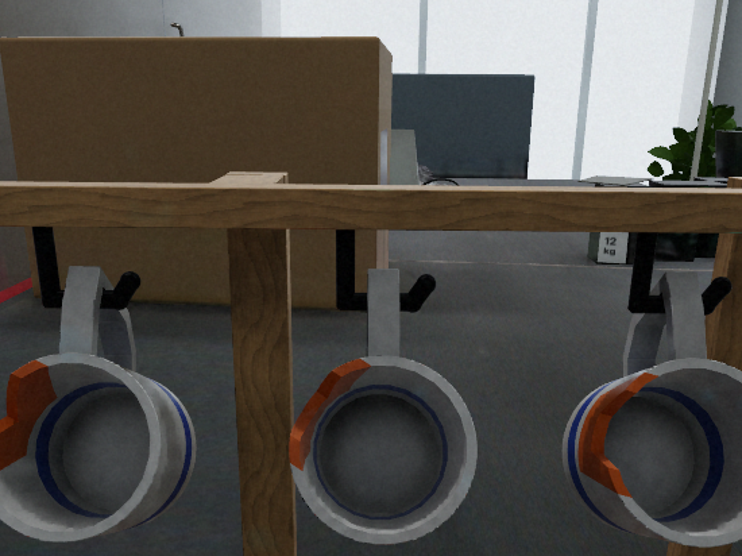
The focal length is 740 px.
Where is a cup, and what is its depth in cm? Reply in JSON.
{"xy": [364, 464], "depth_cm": 27.1}
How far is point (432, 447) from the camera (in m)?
0.27
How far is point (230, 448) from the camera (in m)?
0.61
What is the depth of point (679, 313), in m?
0.23
